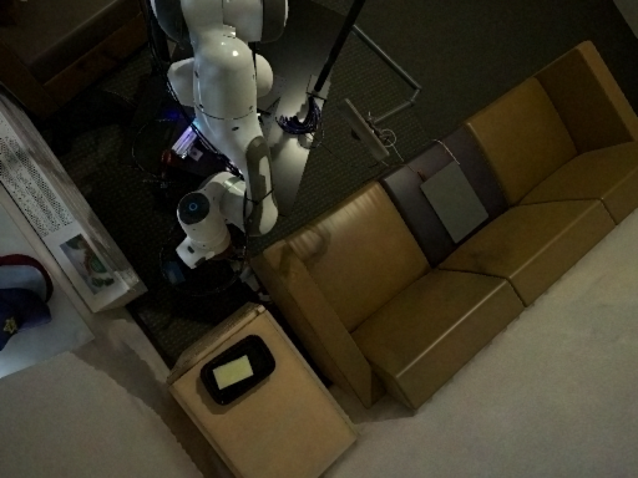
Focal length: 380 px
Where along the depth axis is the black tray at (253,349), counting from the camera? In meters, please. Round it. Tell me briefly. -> The black tray at (253,349) sits about 1.3 m away.
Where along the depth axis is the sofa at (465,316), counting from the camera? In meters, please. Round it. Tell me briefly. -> The sofa at (465,316) sits about 1.4 m away.
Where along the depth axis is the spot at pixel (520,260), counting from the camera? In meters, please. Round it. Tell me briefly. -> The spot at pixel (520,260) sits about 1.5 m away.
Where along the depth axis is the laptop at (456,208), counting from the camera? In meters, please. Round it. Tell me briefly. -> The laptop at (456,208) sits about 1.9 m away.
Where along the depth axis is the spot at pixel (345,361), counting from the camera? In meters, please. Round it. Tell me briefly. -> The spot at pixel (345,361) sits about 1.4 m away.
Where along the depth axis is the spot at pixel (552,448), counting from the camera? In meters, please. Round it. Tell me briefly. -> The spot at pixel (552,448) sits about 0.9 m away.
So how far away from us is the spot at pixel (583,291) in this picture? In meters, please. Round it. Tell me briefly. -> Somewhere near 1.4 m.
